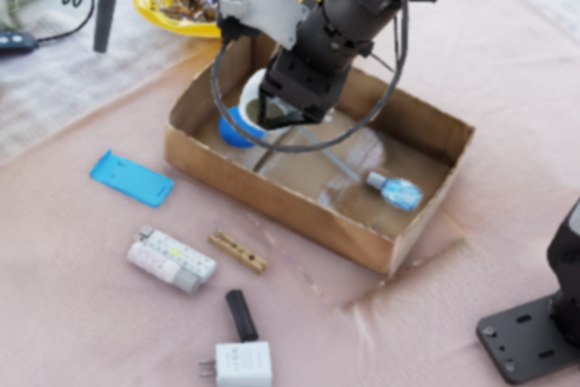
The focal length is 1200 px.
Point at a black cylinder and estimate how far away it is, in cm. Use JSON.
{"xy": [243, 328], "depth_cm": 108.4}
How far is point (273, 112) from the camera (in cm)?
114.8
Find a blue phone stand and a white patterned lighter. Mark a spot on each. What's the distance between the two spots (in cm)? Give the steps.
Blue phone stand: at (105, 171), depth ~ 120.9 cm
White patterned lighter: at (203, 262), depth ~ 113.3 cm
Difference across the image ~ 13.4 cm
Depth difference = 120.9 - 113.3 = 7.6 cm
Distance = sqrt(difference across the image**2 + depth difference**2) = sqrt(13.4**2 + 7.6**2) = 15.4 cm
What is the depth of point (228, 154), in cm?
123.0
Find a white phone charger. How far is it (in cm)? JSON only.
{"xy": [235, 359], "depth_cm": 105.5}
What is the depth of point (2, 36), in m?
1.31
